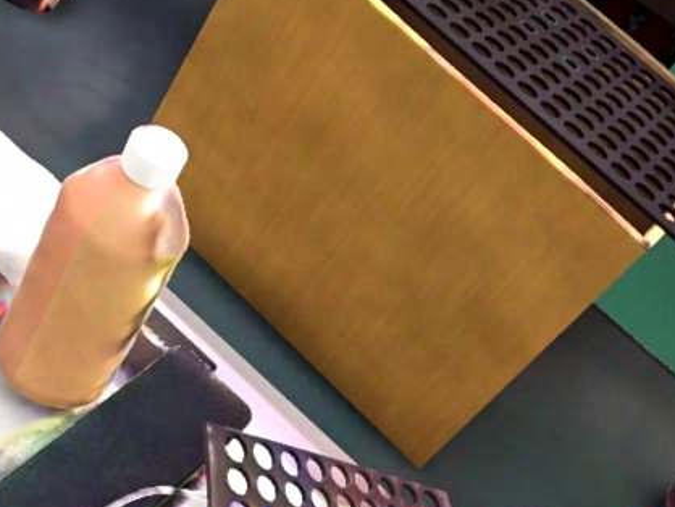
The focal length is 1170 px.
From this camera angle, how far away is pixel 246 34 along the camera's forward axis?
758 millimetres

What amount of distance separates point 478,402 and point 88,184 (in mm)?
319

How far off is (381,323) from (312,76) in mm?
166

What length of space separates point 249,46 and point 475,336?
0.773 feet

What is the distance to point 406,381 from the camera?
0.778 m

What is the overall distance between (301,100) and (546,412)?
324 mm

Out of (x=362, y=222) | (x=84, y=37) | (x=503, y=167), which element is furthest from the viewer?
(x=84, y=37)

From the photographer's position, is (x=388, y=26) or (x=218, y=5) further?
(x=218, y=5)

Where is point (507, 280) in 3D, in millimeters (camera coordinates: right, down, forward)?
(104, 16, 717)

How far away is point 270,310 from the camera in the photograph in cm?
82.0

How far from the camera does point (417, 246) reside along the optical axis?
742mm

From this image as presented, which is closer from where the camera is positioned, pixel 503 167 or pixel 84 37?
pixel 503 167

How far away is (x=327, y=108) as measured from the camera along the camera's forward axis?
0.744 m

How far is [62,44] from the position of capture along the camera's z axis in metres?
0.933

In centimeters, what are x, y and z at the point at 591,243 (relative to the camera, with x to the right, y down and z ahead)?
(14.7, -0.6, 68.3)

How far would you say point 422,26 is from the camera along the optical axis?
972 mm

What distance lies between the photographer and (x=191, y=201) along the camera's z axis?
2.713 ft
